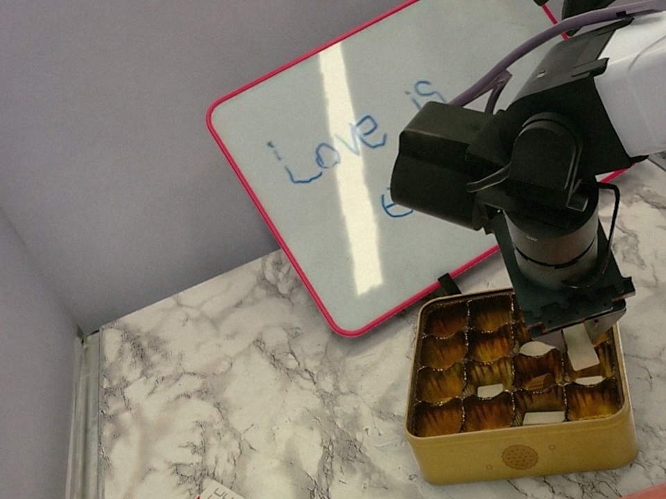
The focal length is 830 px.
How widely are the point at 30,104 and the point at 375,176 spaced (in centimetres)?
41.3

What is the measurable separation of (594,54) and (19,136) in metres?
0.76

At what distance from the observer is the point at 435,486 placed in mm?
697

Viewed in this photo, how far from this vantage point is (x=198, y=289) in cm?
108.9

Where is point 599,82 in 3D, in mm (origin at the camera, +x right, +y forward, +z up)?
(133, 406, 84)

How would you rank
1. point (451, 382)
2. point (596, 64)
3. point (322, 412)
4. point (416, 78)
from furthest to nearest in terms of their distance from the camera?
point (416, 78) > point (322, 412) > point (451, 382) > point (596, 64)

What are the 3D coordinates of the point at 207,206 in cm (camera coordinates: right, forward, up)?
(-16.5, 109.8, 5.6)

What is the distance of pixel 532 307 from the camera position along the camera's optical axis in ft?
1.88

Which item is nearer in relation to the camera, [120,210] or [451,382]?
[451,382]

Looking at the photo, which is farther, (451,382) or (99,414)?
(99,414)

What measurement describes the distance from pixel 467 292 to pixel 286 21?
40.0cm

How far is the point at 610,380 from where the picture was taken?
65.6cm

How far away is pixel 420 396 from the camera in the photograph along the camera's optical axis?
724 mm

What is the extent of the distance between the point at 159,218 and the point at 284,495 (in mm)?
466

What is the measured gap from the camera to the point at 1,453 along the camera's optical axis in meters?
0.77

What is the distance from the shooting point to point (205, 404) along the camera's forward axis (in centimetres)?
89.2

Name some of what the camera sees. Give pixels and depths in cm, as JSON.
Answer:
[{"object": "gold chocolate box", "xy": [611, 432], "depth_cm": 62.5}]

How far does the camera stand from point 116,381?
3.222 ft
